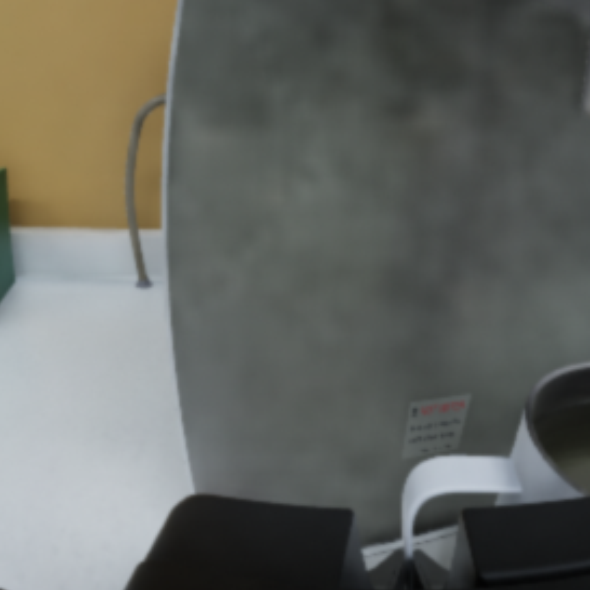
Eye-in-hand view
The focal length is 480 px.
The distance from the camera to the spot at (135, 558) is 20 cm.
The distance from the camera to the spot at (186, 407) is 15 cm.
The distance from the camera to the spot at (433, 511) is 19 cm.
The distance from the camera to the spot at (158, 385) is 33 cm.
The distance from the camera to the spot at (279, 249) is 13 cm.
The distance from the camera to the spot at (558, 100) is 13 cm.
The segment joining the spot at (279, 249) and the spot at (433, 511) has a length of 14 cm.
